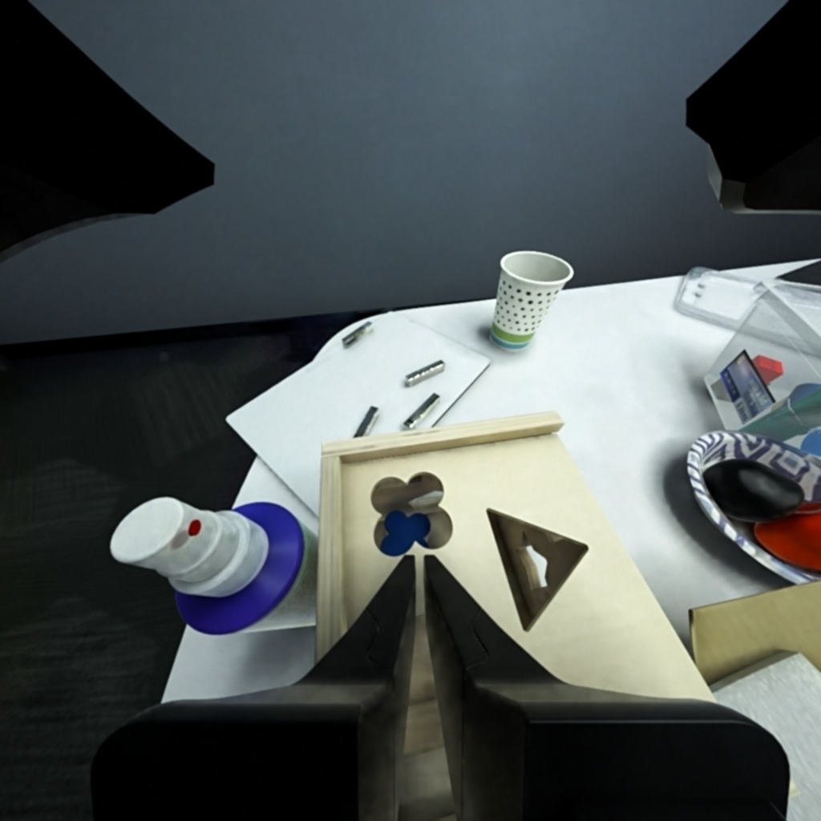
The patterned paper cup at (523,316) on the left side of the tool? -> No.
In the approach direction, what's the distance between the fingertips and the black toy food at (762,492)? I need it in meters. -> ~0.122 meters.
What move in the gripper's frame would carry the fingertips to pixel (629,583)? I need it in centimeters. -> Right 9.3 centimeters, down 1.7 centimeters, forward 1.5 centimeters.
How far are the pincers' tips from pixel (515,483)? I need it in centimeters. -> ~7.2 centimeters.
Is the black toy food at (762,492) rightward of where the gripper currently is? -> Yes.
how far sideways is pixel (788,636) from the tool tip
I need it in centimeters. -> Right 21.4 centimeters.
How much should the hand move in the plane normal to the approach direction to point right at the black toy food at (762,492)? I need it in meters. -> Right 0.294 meters, down 0.017 meters.
